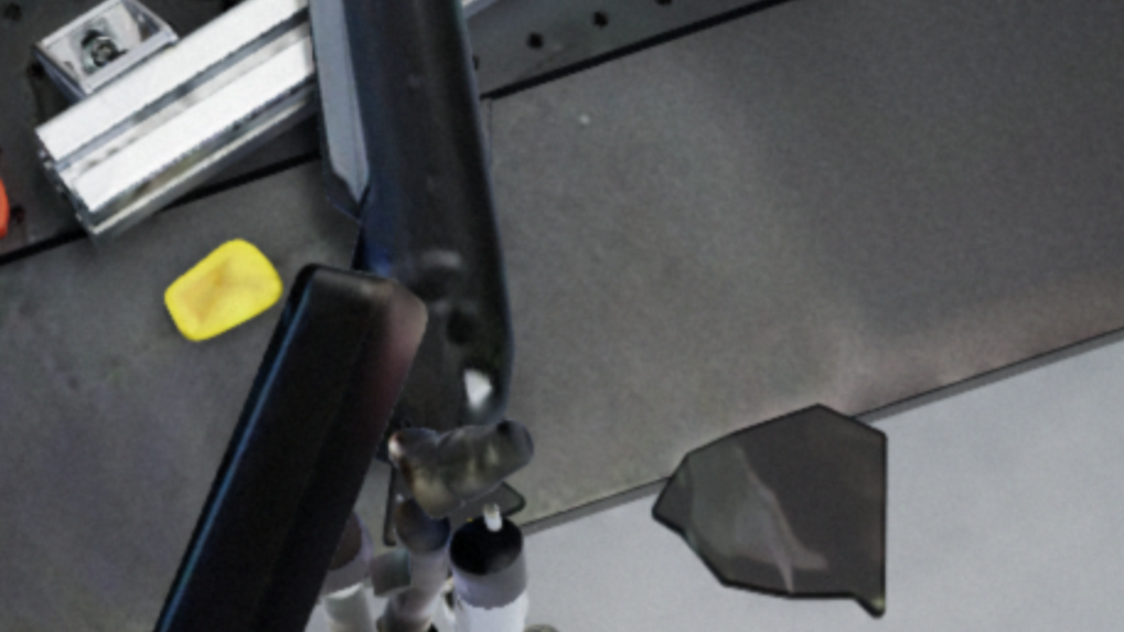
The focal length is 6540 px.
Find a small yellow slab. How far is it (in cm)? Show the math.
Pixel: (202, 303)
Opposite edges: (174, 319), (267, 263)
Size in pixels = √((267 - 174)² + (319 - 263)²) = 109 px
Physical size ≈ 4.1 cm
Distance = focal length × physical size / size in pixels = 6540 × 4.1 / 109 = 246.0 cm
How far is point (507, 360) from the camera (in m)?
2.365
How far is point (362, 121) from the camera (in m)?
2.354
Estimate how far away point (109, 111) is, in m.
2.374
